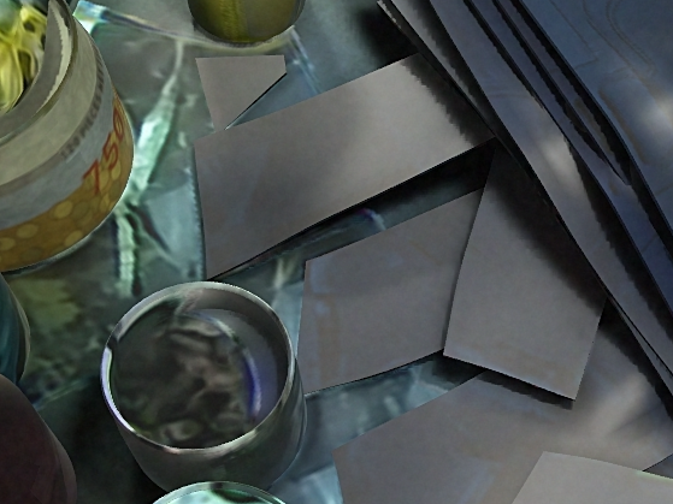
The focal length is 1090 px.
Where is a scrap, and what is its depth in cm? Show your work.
Pixel: (248, 82)
Opposite edges: (204, 95), (286, 73)
Size in pixels = sqrt((286 - 204)^2 + (95 - 73)^2) = 85 px
Physical size: about 4.9 cm
Distance from the camera = focal length * physical size / size in pixels = 1090 * 4.9 / 85 = 62.8 cm
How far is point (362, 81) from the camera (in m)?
0.598
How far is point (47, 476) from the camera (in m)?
0.468
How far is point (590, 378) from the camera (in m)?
0.524
